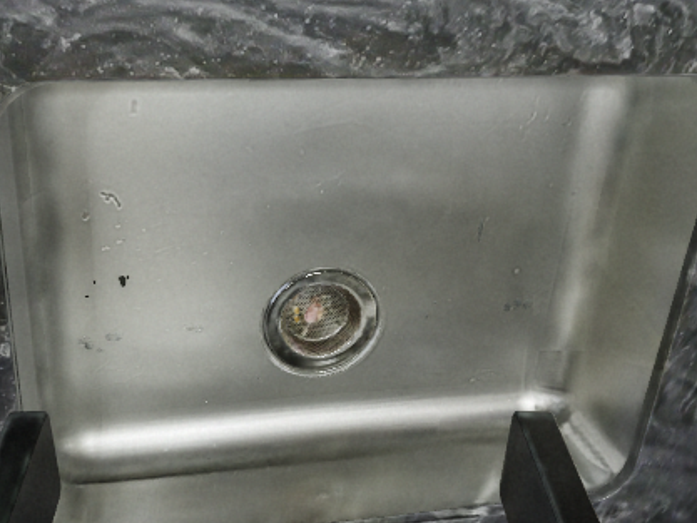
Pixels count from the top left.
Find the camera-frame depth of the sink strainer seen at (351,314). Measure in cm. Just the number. 81.6
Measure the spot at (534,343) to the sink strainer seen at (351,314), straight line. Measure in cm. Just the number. 19.3
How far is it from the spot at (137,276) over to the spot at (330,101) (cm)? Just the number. 22.3
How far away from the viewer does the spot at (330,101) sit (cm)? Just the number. 69.4
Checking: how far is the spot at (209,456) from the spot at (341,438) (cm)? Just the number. 13.3
